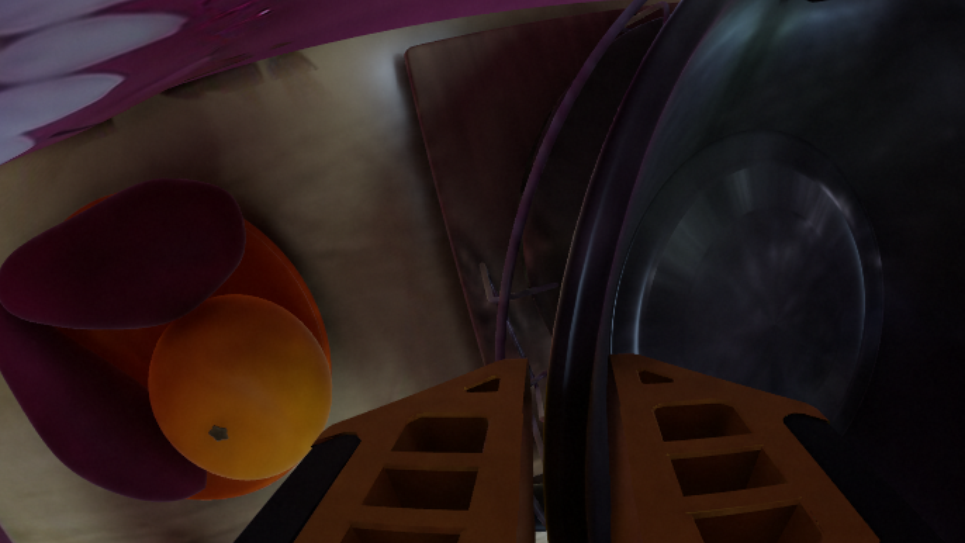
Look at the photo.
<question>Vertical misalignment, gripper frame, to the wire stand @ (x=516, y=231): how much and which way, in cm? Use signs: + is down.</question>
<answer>-1.1</answer>
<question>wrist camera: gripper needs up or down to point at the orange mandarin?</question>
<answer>down</answer>
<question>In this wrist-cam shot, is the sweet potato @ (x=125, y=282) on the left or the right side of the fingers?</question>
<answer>left</answer>
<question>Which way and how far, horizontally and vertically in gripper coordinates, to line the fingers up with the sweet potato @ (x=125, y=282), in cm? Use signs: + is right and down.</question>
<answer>(-14.1, 2.1)</answer>
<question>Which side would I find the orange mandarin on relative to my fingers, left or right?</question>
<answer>left</answer>
